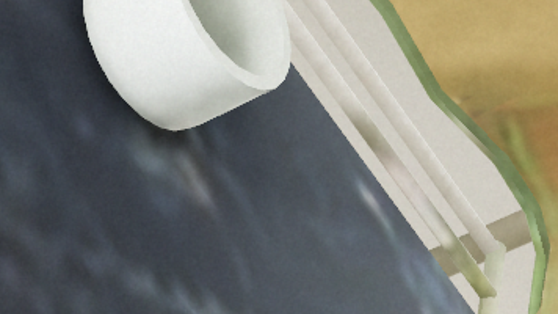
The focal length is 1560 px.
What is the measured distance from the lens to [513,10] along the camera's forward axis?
77.0 centimetres

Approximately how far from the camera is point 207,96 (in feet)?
0.779

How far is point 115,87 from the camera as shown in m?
0.237

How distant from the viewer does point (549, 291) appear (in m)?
0.844

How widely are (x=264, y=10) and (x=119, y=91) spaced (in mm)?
32

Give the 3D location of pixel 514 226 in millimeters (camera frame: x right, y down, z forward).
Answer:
(166, 49, 1104)

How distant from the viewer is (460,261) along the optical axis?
104.2cm

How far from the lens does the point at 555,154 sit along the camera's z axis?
0.805 meters

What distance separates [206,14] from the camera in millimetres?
261

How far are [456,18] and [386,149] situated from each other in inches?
9.50

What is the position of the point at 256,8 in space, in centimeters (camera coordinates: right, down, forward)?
(-0.4, -2.4, 25.7)

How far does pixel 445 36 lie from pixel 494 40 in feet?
0.079

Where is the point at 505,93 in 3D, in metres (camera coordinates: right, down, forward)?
(0.115, -0.032, 0.793)

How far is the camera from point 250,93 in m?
0.240

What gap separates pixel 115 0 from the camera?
236 millimetres
